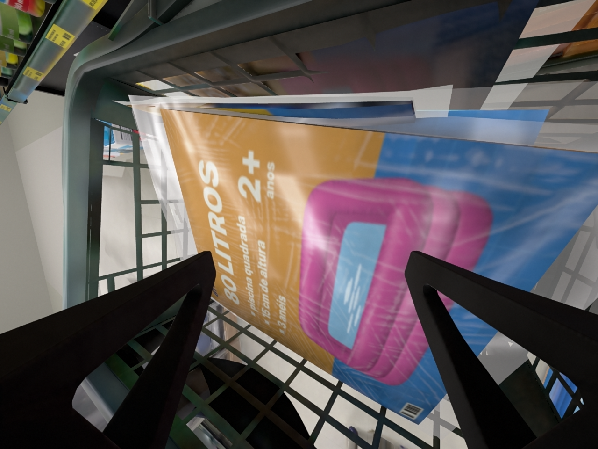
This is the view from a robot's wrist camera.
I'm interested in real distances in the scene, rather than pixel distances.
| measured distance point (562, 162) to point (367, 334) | 14.6 centimetres |
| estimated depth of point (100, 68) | 18.2 centimetres |
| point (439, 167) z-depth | 10.4 centimetres |
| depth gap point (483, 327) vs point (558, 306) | 7.9 centimetres |
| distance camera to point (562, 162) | 8.6 centimetres |
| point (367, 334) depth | 16.9 centimetres |
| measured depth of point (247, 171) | 16.2 centimetres |
